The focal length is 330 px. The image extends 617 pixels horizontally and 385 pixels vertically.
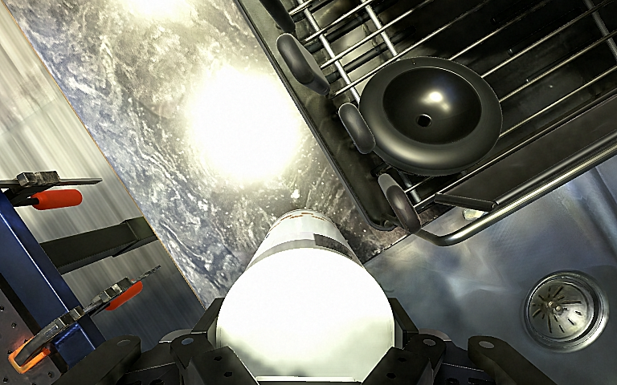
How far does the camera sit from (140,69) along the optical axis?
12.27 inches

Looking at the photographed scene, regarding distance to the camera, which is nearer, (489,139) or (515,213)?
(489,139)

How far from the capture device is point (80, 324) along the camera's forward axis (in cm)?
42.5

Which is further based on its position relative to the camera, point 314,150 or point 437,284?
point 437,284

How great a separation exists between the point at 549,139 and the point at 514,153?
0.02 metres

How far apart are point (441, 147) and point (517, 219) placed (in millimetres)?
357

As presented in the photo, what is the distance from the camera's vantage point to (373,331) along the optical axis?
0.14 m

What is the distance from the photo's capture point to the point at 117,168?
317 millimetres

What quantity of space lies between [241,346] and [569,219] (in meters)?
0.52

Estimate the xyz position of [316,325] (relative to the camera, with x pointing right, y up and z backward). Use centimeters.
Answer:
(0.4, -5.6, -13.8)

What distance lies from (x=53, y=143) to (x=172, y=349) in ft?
4.53

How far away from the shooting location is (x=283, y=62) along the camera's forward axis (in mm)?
276

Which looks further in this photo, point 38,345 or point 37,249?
point 37,249

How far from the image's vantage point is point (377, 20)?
0.25 meters

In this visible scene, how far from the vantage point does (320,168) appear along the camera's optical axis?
317mm

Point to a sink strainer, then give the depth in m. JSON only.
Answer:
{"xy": [561, 314], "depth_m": 0.505}

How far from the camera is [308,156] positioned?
1.039 feet

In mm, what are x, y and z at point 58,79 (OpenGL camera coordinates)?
(-237, 108, -312)
